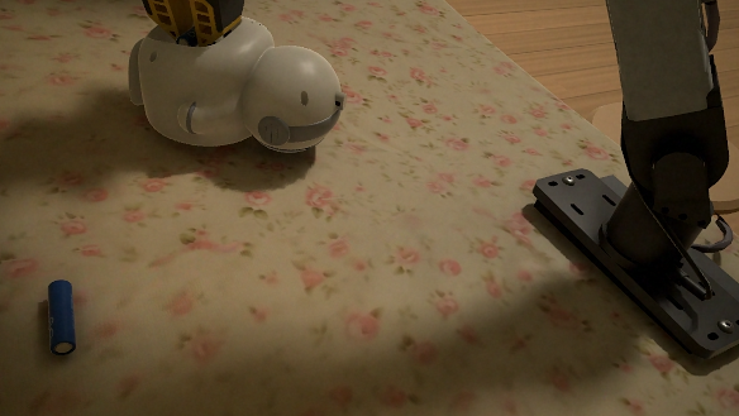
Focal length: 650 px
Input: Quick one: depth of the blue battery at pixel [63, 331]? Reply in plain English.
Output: The distance between the camera and the blue battery at pixel [63, 331] comes out to 38.0 centimetres.
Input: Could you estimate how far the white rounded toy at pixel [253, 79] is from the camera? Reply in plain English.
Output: The range from the camera to the white rounded toy at pixel [253, 79] is 53.0 centimetres.
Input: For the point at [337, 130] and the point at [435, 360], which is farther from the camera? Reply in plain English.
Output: For the point at [337, 130] versus the point at [435, 360], the deeper object is the point at [337, 130].
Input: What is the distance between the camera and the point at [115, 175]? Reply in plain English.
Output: The estimated depth of the point at [115, 175] from the camera is 51.6 centimetres.
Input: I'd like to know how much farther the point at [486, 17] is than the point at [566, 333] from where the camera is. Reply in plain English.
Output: With the point at [566, 333] set to zero depth, the point at [486, 17] sits at 167.7 centimetres.
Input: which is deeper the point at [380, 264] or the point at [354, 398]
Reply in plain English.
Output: Of the two, the point at [380, 264] and the point at [354, 398], the farther is the point at [380, 264].
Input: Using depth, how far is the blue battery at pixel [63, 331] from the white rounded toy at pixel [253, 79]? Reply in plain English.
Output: Straight-line distance, the blue battery at pixel [63, 331] to the white rounded toy at pixel [253, 79]: 24.6 centimetres.
